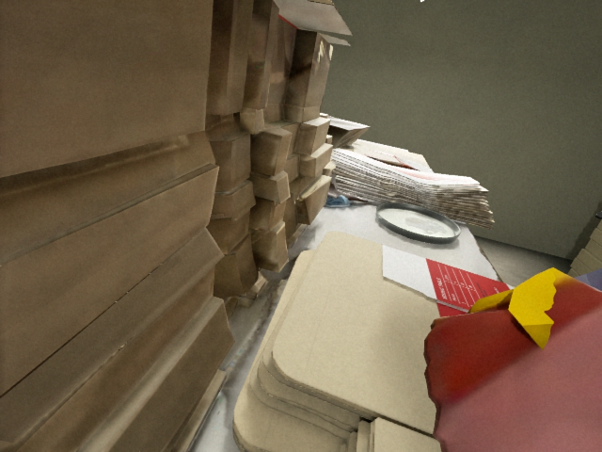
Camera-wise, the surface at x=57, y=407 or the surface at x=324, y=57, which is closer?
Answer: the surface at x=57, y=407
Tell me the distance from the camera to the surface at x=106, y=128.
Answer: 9.0 cm
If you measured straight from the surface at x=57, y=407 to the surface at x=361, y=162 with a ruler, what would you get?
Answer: 67.8 cm
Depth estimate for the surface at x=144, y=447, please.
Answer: 13.3 cm
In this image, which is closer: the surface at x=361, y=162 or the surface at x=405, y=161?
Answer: the surface at x=361, y=162
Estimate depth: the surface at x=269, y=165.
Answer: 25.3 cm
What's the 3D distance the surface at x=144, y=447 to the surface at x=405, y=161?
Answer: 104.1 cm
